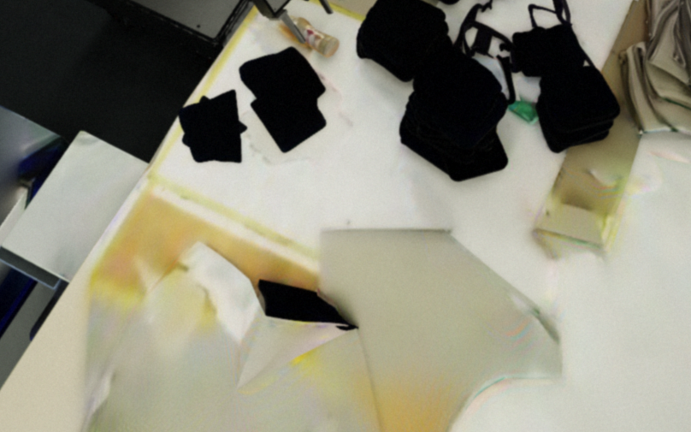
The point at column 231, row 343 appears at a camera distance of 119 cm.
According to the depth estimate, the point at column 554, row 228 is 131 cm from the camera.
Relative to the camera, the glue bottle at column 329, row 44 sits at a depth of 135 cm.
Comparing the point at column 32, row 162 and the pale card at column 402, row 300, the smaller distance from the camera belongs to the pale card at column 402, row 300.
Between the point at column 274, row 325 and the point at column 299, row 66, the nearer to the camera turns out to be the point at column 274, row 325.
